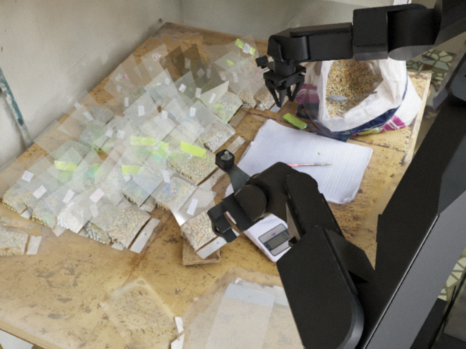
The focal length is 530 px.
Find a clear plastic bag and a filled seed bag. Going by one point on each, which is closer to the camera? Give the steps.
Clear plastic bag: at (244, 322), depth ≈ 97.5 cm
Filled seed bag: at (121, 222), depth ≈ 115.8 cm
Depths: 97.5 < 115.8
Answer: clear plastic bag
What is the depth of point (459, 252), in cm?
58.5
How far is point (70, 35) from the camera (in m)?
1.559
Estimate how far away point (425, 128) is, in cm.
266.5
